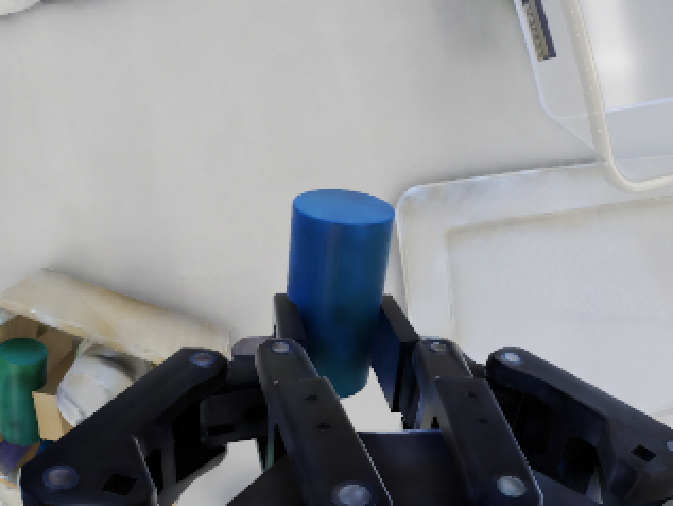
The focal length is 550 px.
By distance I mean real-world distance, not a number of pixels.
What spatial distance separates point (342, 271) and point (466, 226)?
179 mm

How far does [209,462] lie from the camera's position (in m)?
0.12

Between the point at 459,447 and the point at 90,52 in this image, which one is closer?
the point at 459,447

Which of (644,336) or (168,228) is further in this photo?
(644,336)

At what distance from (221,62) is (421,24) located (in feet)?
0.37

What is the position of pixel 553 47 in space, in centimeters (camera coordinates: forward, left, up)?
(24.0, -10.6, 9.9)

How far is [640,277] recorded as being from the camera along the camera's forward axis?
324 millimetres

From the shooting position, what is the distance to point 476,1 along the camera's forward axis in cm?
28.9

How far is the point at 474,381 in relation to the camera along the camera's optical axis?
0.359 feet

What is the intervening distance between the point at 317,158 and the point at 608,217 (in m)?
0.18

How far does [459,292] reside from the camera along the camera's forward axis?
1.055 ft

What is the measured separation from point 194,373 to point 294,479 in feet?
0.12

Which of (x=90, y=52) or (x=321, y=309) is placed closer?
(x=321, y=309)

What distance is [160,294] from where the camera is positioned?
12.64 inches

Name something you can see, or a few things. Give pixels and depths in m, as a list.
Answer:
- blue cylinder [321,230]: 0.147 m

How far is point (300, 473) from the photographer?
0.08 m

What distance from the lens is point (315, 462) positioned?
0.265 feet

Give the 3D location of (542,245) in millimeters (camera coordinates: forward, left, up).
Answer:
(317, -125, 6)
